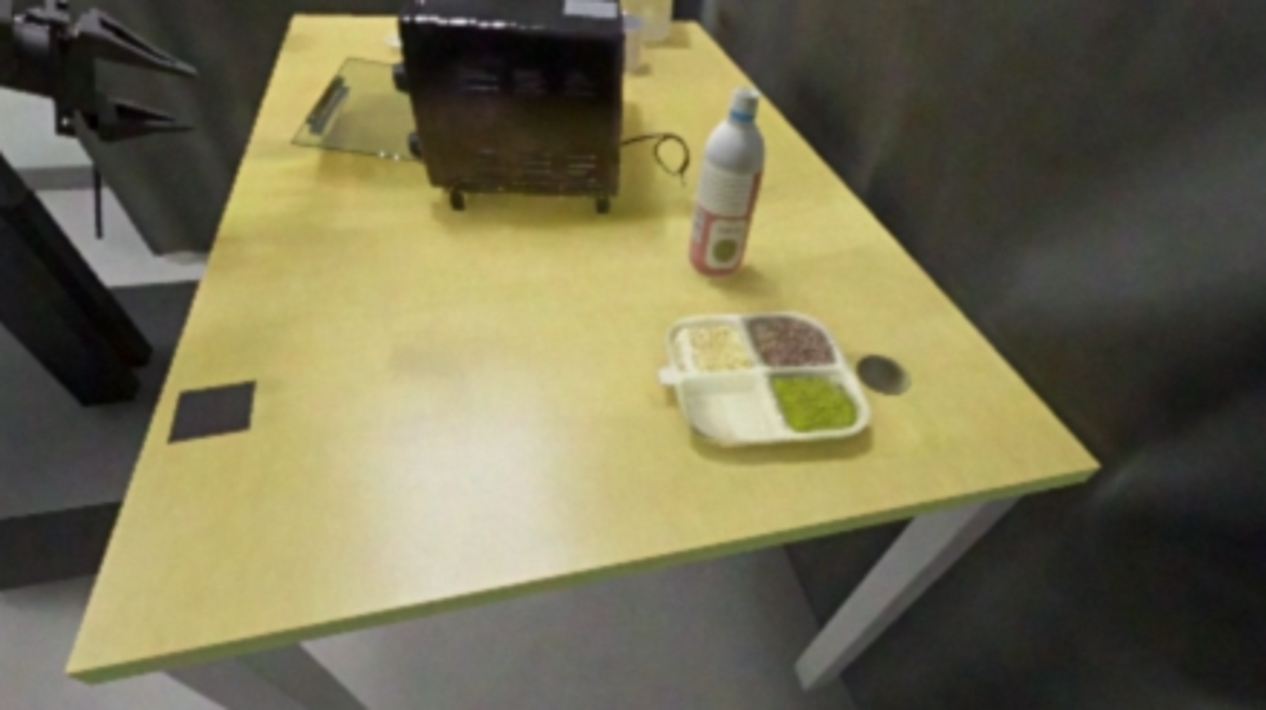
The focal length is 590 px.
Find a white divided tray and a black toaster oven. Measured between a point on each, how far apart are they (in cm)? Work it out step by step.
White divided tray: at (800, 379), depth ≈ 56.9 cm
Black toaster oven: at (468, 88), depth ≈ 62.5 cm
Offset across the image ≈ 46.0 cm
Depth offset = 62.5 - 56.9 = 5.6 cm
Straight-line distance = sqrt(offset across the image^2 + depth offset^2) = sqrt(46.0^2 + 5.6^2) = 46.3 cm
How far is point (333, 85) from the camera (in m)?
0.824
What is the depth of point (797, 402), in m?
0.549
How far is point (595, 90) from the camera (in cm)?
63.9
